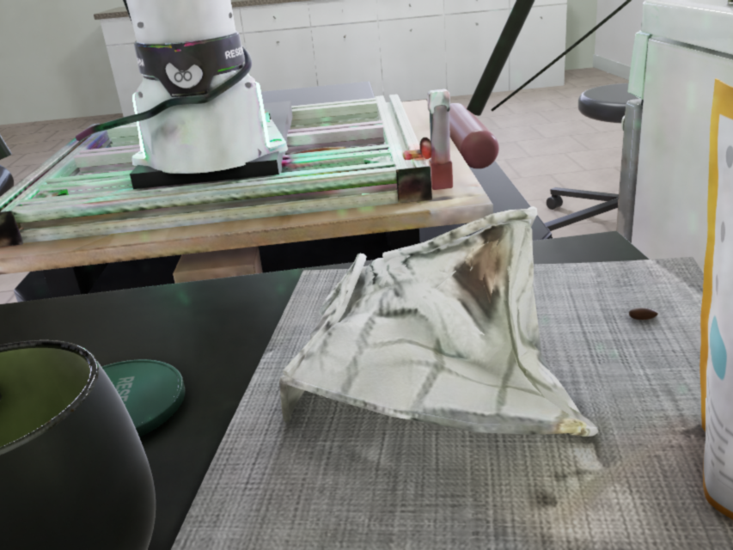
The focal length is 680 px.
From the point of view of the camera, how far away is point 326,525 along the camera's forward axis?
13.23 inches

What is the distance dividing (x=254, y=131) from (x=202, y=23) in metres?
0.130

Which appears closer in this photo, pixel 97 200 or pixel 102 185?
pixel 97 200

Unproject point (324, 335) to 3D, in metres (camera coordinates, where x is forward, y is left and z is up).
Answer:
(0.394, 0.024, -0.035)

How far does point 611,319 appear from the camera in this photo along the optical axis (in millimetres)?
486

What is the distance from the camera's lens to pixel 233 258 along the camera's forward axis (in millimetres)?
813

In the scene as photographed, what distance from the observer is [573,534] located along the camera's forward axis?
0.316 metres

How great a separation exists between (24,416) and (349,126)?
2.360 feet

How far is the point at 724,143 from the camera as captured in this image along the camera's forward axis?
30.4cm

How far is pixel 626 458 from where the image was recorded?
1.173ft

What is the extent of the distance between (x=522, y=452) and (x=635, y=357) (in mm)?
123

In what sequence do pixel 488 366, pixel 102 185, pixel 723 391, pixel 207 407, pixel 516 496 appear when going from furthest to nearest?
1. pixel 102 185
2. pixel 207 407
3. pixel 488 366
4. pixel 516 496
5. pixel 723 391

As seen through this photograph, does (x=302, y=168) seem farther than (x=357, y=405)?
Yes

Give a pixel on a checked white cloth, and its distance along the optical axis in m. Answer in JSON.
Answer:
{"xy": [407, 352], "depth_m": 0.370}

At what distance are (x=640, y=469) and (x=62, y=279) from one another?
2.596 feet

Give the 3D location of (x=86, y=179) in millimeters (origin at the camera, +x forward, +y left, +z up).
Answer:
(859, 348, 119)

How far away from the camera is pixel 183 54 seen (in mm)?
730

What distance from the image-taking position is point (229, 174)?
796mm
